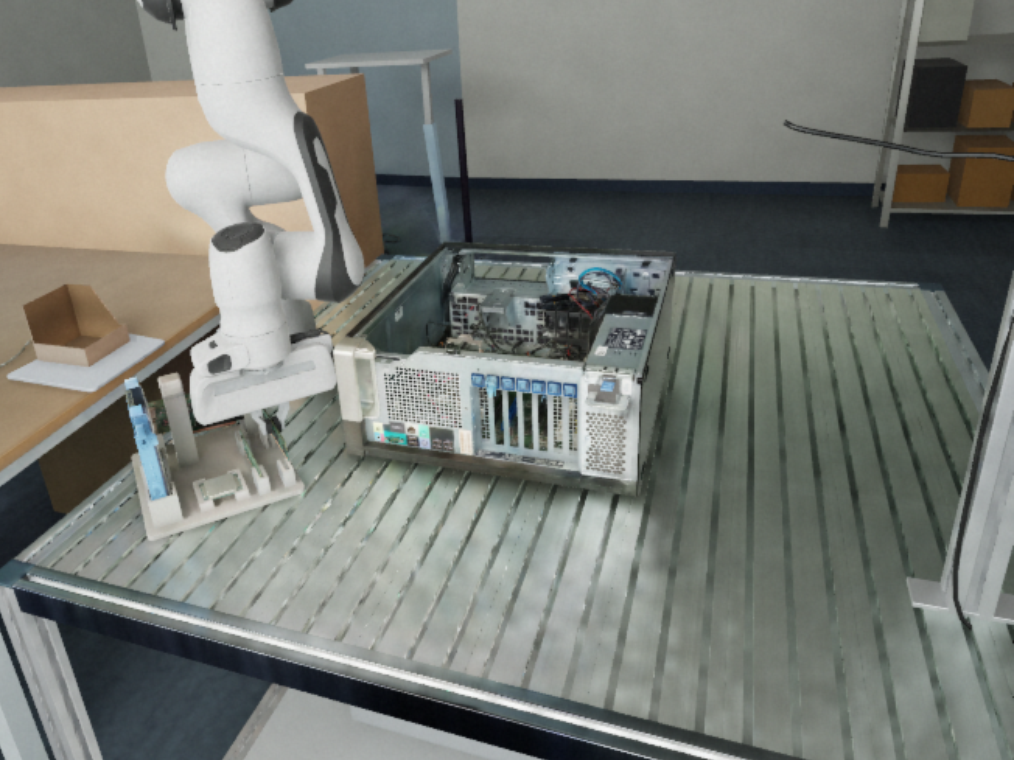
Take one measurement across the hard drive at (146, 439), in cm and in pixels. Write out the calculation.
Actual size ≈ 16.6 cm
Opposite edges: (131, 377), (160, 497)
Size in the image = √((160 − 131)² + (497 − 377)²) = 123 px
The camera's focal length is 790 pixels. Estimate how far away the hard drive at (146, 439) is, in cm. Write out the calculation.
Distance = focal length × actual size ÷ size in the image = 790 × 16.6 ÷ 123 = 106.6 cm
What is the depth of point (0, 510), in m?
2.534
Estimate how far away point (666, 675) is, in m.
0.761
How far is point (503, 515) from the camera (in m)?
1.003
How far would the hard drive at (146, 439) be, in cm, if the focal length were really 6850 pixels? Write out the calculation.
Distance = focal length × actual size ÷ size in the image = 6850 × 16.6 ÷ 123 = 924.5 cm
